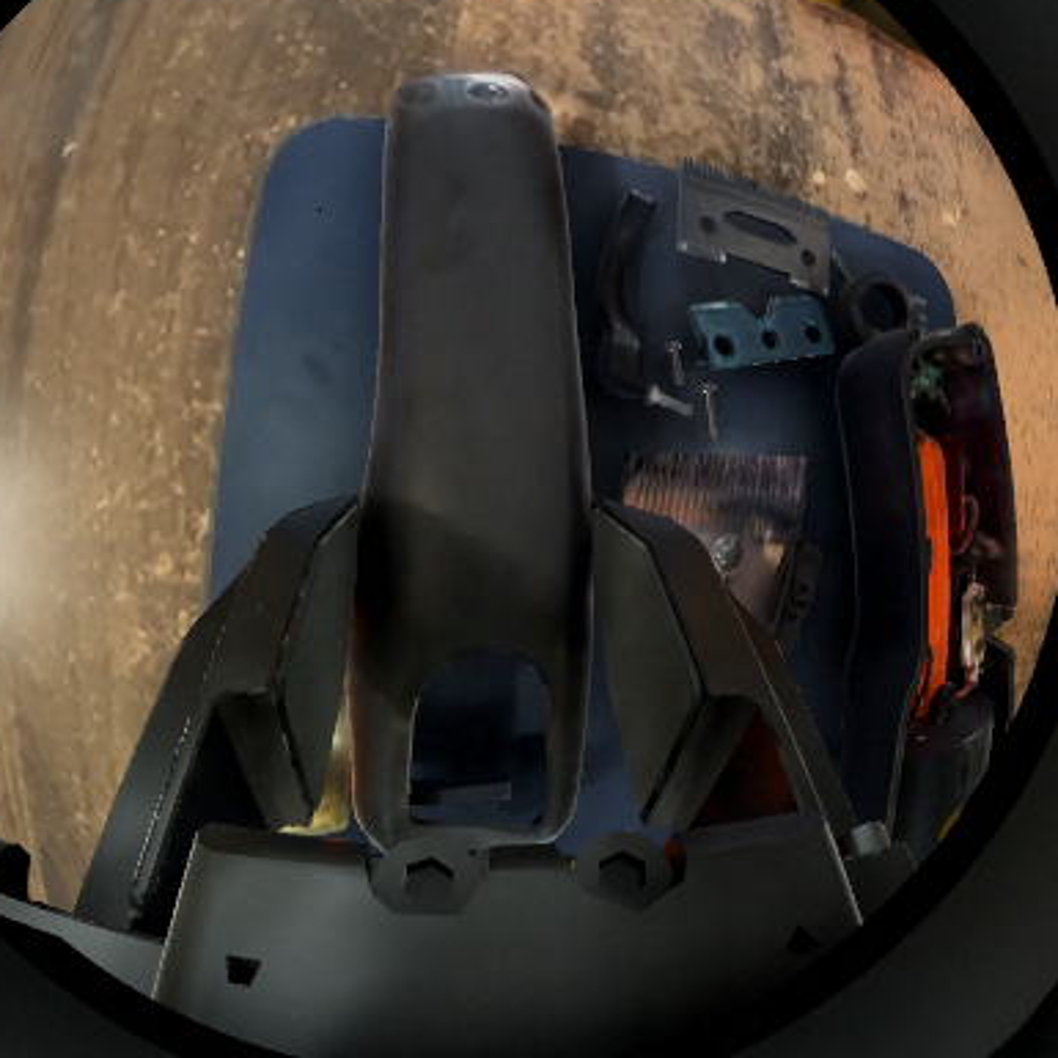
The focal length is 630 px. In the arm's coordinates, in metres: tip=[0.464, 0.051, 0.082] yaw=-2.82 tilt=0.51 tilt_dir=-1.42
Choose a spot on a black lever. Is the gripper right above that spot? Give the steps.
Black lever: pixel (619, 358)
Going straight down, the gripper lands at: (466, 501)
Error right in the picture: about 0.028 m
Error up in the picture: about 0.028 m
Picture right, in the arm's axes = (cos(yaw), sin(yaw)) = (cos(-2.82), sin(-2.82)) = (-0.949, -0.316)
Picture up, in the arm's axes = (-sin(yaw), cos(yaw)) = (0.316, -0.949)
Move = error right * picture right + error up * picture up = 0.028 * (-0.949, -0.316) + 0.028 * (0.316, -0.949) = (-0.018, -0.035) m
Goal = tip + move = (0.464, 0.051) + (-0.018, -0.035) = (0.446, 0.016) m
Length of the move = sqrt((-0.018)^2 + (-0.035)^2) = 0.039 m
Lined up (within 0.02 m)? 0.039 >= 0.02, so no
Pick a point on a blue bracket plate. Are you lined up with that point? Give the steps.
Blue bracket plate: pixel (726, 320)
Going straight down, the gripper lands at: (466, 501)
Error right in the picture: about 0.053 m
Error up in the picture: about 0.037 m
Picture right, in the arm's axes = (cos(yaw), sin(yaw)) = (cos(-2.82), sin(-2.82)) = (-0.949, -0.316)
Picture up, in the arm's axes = (-sin(yaw), cos(yaw)) = (0.316, -0.949)
Move = error right * picture right + error up * picture up = 0.053 * (-0.949, -0.316) + 0.037 * (0.316, -0.949) = (-0.039, -0.052) m
Goal = tip + move = (0.464, 0.051) + (-0.039, -0.052) = (0.425, -0.001) m
Length of the move = sqrt((-0.039)^2 + (-0.052)^2) = 0.065 m
Lined up (within 0.02 m)? 0.065 >= 0.02, so no
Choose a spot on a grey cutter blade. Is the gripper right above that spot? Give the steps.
Grey cutter blade: pixel (702, 190)
Going straight down, the gripper lands at: (466, 501)
Error right in the picture: about 0.052 m
Error up in the picture: about 0.067 m
Picture right, in the arm's axes = (cos(yaw), sin(yaw)) = (cos(-2.82), sin(-2.82)) = (-0.949, -0.316)
Picture up, in the arm's axes = (-sin(yaw), cos(yaw)) = (0.316, -0.949)
Move = error right * picture right + error up * picture up = 0.052 * (-0.949, -0.316) + 0.067 * (0.316, -0.949) = (-0.028, -0.080) m
Goal = tip + move = (0.464, 0.051) + (-0.028, -0.080) = (0.436, -0.029) m
Length of the move = sqrt((-0.028)^2 + (-0.080)^2) = 0.085 m
Lined up (within 0.02 m)? 0.085 >= 0.02, so no
